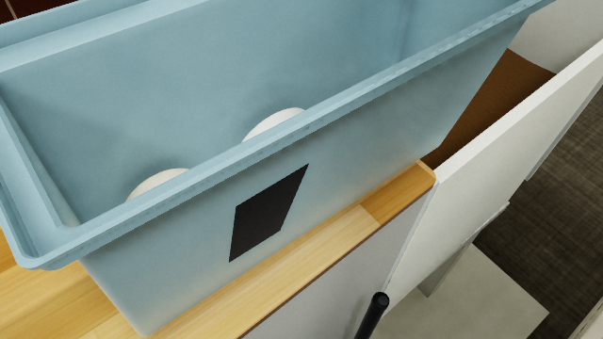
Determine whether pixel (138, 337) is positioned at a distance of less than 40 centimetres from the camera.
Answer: yes
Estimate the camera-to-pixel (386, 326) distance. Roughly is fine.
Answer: 97 centimetres
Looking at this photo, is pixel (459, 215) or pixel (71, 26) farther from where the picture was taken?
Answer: pixel (459, 215)
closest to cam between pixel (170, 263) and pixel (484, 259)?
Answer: pixel (170, 263)
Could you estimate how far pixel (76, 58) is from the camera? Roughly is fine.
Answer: 18 centimetres
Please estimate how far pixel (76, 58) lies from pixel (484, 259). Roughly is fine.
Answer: 108 centimetres
